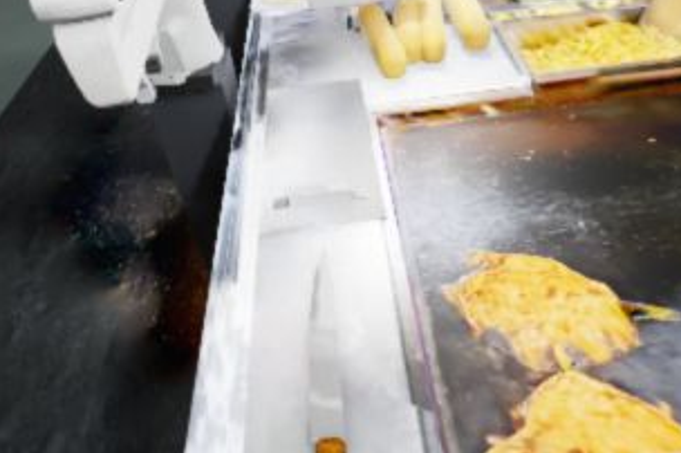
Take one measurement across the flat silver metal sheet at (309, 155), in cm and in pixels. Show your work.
Real size ≈ 14.6 cm
Endpoints: (262, 160), (373, 149)
Size in the image = √((373 − 262)² + (160 − 149)²) = 112 px
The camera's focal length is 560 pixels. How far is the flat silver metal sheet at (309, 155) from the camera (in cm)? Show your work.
Depth = focal length × real size ÷ size in the image = 560 × 14.6 ÷ 112 = 73.0 cm
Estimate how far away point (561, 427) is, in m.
0.437
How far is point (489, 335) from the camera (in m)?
0.525
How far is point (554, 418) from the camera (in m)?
0.444
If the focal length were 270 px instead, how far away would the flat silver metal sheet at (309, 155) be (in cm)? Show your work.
Depth = focal length × real size ÷ size in the image = 270 × 14.6 ÷ 112 = 35.2 cm
